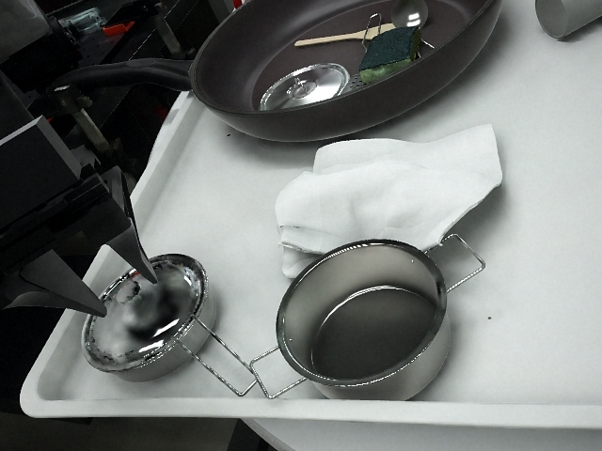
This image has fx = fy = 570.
range to the white cloth located at (332, 207): 0.380 metres
sensor-to-steel pot located at (381, 292) distance: 0.367 metres
measured depth of the spot at pixel (241, 272): 0.435 metres
farther-by the spot at pixel (158, 43) vs the spot at pixel (311, 296): 0.414 metres
the spot at pixel (499, 273) z distance from camera: 0.346 metres
